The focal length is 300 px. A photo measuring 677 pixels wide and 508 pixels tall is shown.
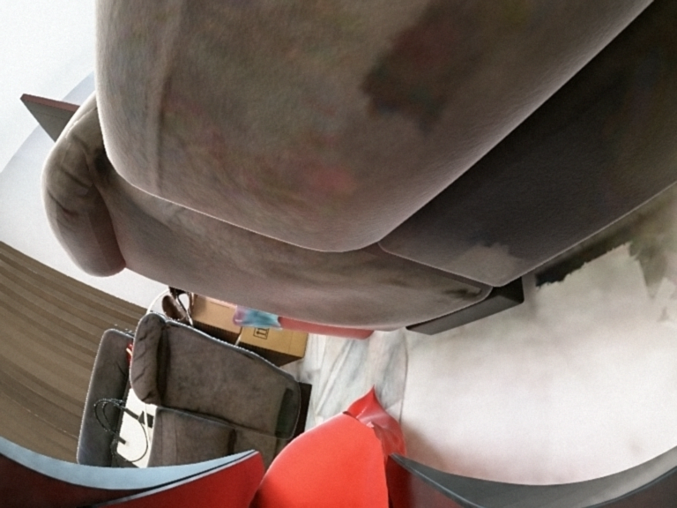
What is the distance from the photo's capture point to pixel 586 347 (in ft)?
0.680

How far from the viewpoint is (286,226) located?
16.6cm

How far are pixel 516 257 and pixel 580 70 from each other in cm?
16.8

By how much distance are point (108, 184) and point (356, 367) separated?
0.611 metres

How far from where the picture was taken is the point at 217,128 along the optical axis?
105 mm

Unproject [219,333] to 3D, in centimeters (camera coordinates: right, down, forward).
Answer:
(-47.0, 31.6, 109.9)

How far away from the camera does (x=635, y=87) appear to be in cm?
6.7

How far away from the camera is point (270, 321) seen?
576 millimetres

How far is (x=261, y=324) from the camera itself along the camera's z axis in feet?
1.900

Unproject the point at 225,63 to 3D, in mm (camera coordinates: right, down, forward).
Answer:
(-37, -62, 79)

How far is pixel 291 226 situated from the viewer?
165mm

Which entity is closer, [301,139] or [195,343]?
[301,139]

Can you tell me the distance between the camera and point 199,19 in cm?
6.6

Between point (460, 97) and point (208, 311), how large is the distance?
1083 millimetres

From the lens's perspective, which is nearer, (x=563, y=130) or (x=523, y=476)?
(x=563, y=130)

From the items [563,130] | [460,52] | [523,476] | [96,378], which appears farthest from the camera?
[96,378]

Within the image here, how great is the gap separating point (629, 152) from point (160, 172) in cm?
25.6
